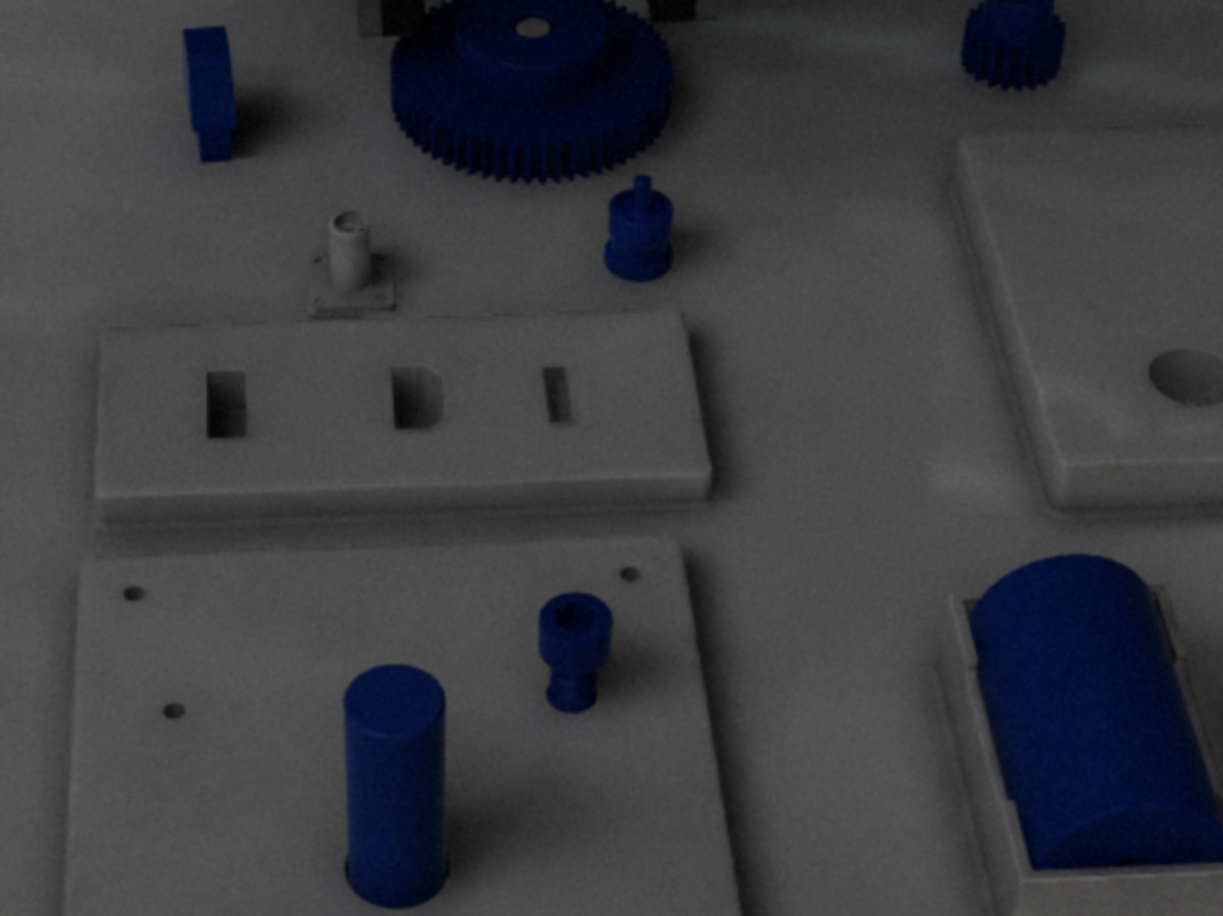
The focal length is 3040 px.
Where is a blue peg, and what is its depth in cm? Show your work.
Pixel: (392, 797)
Endpoints: (346, 787), (444, 787)
Apparent size = 444 - 346 = 98 px
Real size: about 1.5 cm
Distance = focal length * real size / apparent size = 3040 * 1.5 / 98 = 46.5 cm
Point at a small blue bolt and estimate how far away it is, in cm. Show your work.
Pixel: (561, 636)
Endpoints: (575, 591), (575, 713)
Apparent size = 713 - 591 = 122 px
Real size: about 2.2 cm
Distance = focal length * real size / apparent size = 3040 * 2.2 / 122 = 54.8 cm
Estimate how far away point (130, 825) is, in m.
0.510
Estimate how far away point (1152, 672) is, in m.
0.507
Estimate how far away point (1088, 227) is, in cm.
62.3
